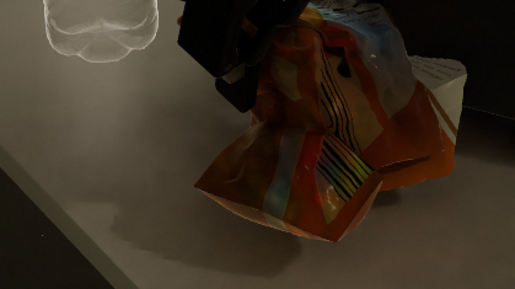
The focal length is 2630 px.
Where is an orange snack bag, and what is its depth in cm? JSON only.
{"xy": [389, 126], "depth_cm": 125.1}
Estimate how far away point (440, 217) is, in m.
1.292
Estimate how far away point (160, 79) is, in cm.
142.3
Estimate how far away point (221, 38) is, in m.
1.171
